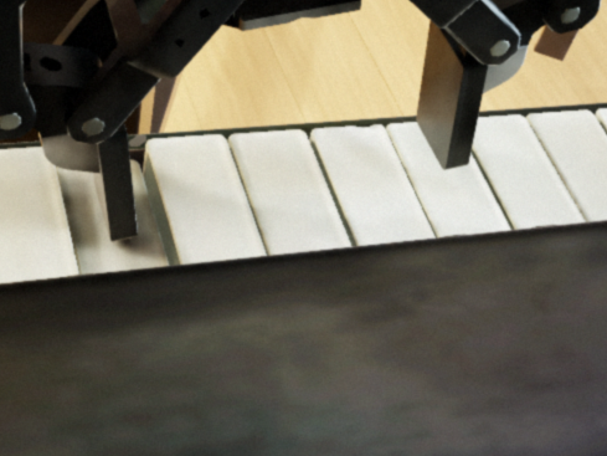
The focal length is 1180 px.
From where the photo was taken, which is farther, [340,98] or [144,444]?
[340,98]

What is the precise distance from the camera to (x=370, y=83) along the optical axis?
1.618 m

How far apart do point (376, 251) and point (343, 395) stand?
0.021m

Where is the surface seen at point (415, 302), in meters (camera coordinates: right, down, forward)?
(0.013, 0.009, 0.142)

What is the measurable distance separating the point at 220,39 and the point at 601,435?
152.7cm

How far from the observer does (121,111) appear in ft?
0.871

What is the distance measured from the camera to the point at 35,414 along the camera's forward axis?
0.123 meters

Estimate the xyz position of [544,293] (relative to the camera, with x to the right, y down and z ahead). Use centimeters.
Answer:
(3.0, 0.8, 14.7)

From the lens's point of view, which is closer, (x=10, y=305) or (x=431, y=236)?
(x=10, y=305)

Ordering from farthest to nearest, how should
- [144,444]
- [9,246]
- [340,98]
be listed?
[340,98], [9,246], [144,444]

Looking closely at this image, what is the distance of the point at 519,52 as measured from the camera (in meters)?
0.302

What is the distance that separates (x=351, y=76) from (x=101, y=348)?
4.961 feet

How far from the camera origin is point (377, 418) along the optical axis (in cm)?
13.1

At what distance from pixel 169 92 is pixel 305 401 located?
1.171m

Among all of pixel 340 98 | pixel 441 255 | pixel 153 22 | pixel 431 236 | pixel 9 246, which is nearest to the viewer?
pixel 441 255

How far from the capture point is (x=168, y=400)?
0.127m

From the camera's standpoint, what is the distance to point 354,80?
161.7cm

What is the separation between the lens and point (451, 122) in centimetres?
31.0

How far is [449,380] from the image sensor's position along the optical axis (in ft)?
0.447

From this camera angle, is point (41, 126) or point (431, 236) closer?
point (41, 126)

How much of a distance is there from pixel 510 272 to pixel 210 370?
1.63 inches

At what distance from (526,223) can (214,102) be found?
4.027 feet

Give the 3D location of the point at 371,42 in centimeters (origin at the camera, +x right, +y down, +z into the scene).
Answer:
(9.7, -26.3, 168.6)
